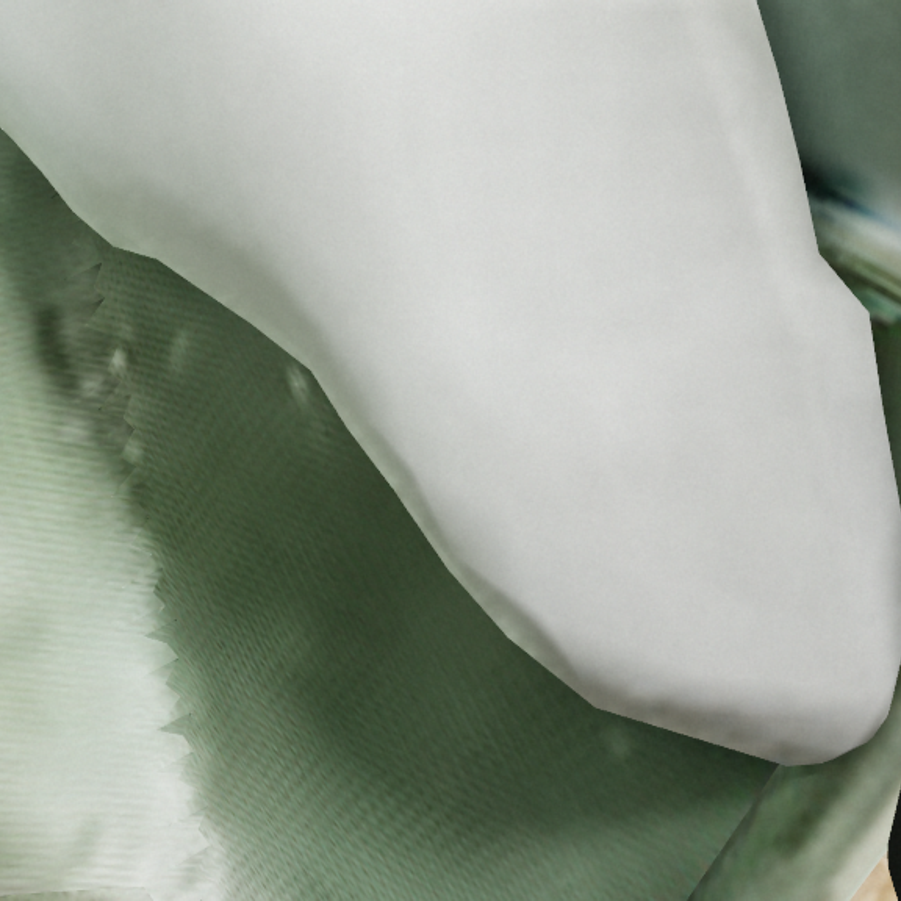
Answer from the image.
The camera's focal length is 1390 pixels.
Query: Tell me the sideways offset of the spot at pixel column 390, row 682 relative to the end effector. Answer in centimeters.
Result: 1.4 centimeters right
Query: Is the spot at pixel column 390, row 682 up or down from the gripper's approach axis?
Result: down
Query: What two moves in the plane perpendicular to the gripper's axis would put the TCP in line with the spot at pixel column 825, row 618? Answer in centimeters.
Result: 5.6 centimeters right / 1.3 centimeters down
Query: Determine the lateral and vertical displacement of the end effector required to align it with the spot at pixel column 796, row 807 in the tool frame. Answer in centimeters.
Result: 5.8 centimeters right / 4.0 centimeters down
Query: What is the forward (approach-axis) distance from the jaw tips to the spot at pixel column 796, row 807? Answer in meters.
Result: about 0.045 meters
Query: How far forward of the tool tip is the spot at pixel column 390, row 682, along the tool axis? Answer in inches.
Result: about 3.8 inches
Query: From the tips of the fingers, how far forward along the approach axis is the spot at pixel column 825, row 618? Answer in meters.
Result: about 0.043 meters
